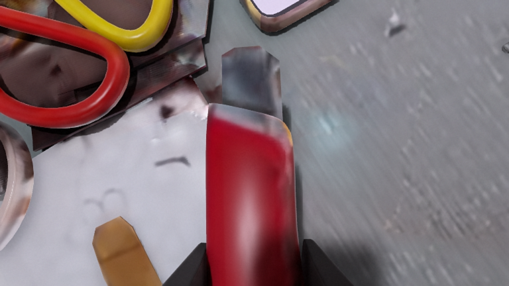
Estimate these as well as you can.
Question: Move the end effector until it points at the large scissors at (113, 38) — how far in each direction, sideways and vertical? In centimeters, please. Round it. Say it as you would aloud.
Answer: seven centimetres left; six centimetres up

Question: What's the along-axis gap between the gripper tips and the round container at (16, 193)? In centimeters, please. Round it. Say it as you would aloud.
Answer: four centimetres

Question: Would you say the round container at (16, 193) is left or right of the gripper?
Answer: left

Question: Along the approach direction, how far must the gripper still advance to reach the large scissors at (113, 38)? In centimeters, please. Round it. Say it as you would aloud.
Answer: eight centimetres

